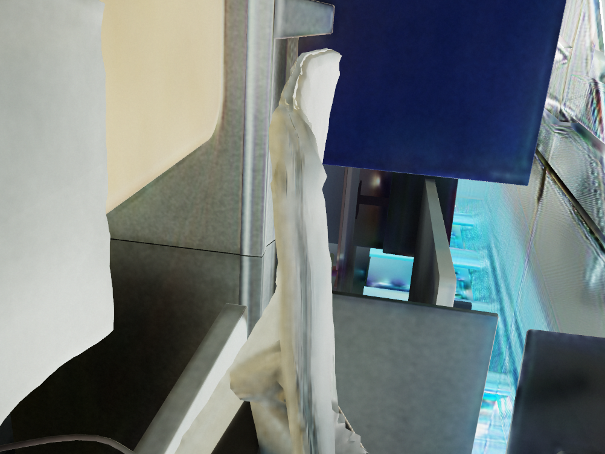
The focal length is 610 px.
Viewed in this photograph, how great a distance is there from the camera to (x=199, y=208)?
0.83 metres

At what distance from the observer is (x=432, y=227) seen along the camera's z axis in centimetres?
129.3

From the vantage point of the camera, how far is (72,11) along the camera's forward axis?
9.25 inches

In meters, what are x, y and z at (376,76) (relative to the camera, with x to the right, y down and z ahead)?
(0.092, -0.187, 0.758)

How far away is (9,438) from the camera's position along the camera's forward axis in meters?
1.71

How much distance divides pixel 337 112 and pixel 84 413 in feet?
2.09

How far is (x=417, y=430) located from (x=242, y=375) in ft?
3.06

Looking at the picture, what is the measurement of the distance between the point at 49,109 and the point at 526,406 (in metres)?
1.29

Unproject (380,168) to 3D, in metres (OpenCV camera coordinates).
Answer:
(0.102, -0.076, 0.798)

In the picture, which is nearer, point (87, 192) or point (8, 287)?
point (8, 287)

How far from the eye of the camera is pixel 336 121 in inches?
31.02

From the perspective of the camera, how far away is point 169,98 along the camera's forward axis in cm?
60.0

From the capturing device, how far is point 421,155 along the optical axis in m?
0.78

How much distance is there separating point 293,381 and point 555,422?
4.536ft

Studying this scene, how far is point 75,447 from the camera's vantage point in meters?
1.02

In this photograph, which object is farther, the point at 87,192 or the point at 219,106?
the point at 219,106

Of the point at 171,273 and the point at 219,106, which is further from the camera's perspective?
the point at 171,273
